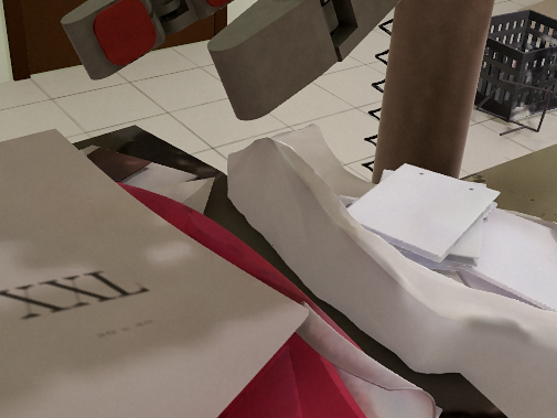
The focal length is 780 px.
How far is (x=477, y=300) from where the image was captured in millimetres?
494

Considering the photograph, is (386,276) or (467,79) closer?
(386,276)

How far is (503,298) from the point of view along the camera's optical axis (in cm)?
49.9

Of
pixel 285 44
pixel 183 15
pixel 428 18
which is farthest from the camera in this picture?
pixel 428 18

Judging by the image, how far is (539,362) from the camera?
0.497 metres

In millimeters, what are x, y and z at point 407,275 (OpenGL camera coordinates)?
(82, -42, -499)

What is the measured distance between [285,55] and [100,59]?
0.129 m

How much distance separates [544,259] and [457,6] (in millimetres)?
667

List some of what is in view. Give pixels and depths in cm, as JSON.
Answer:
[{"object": "blank white card", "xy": [429, 229], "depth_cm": 60.2}]

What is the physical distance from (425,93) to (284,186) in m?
0.777

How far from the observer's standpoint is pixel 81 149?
0.693 meters

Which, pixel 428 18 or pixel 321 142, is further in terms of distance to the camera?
pixel 428 18

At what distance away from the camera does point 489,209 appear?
2.122 ft

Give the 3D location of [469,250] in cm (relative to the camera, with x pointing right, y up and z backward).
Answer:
(14.4, -3.2, -59.1)

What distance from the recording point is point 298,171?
54.1 cm

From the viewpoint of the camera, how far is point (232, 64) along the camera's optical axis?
1.022 ft

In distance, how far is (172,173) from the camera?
27.25 inches

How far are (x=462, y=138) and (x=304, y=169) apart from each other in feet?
2.823
